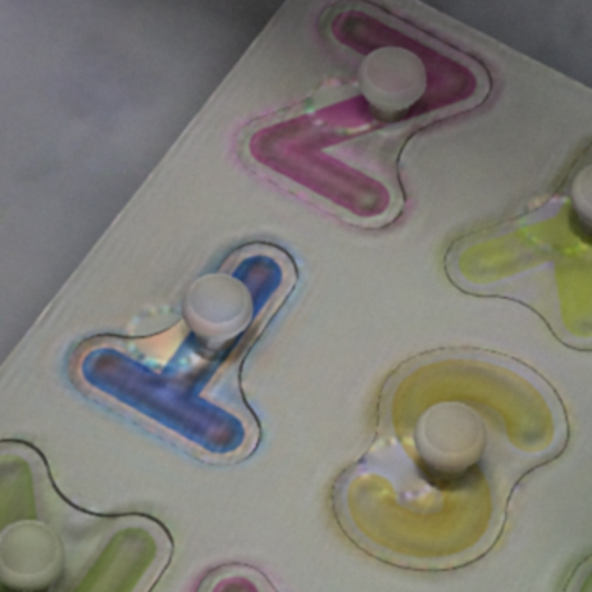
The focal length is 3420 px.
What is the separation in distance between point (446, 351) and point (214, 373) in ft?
0.14

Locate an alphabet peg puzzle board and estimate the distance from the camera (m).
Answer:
[530,130], 0.629 m

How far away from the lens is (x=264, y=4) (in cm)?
64.9

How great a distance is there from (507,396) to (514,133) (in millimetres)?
56

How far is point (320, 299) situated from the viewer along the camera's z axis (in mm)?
608

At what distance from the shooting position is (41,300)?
0.61 metres

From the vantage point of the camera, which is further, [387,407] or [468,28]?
[468,28]

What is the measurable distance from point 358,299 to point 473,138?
41 millimetres

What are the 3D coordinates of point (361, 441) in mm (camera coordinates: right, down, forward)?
(11, 25, 594)

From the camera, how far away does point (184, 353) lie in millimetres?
601

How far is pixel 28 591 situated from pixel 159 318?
0.205ft

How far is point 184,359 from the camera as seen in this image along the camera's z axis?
1.970 ft

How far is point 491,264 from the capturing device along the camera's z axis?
24.14 inches

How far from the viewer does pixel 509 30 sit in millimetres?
648

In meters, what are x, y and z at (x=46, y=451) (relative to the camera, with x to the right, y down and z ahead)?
(-0.043, 0.027, 0.590)

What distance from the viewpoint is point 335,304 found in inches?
23.93

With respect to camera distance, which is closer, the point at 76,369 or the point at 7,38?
the point at 76,369
